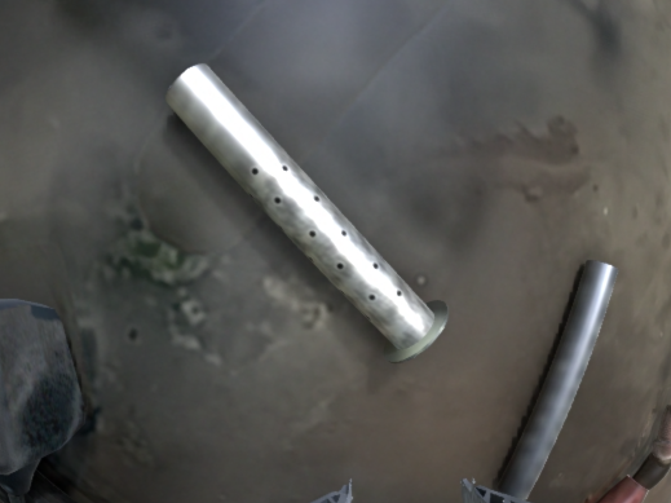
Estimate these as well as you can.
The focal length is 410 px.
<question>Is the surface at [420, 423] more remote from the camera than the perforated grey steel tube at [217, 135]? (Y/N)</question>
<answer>Y.</answer>
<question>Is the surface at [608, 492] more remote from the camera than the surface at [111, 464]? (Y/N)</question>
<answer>Y.</answer>
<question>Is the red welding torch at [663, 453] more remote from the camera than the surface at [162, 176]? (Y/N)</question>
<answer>Y.</answer>
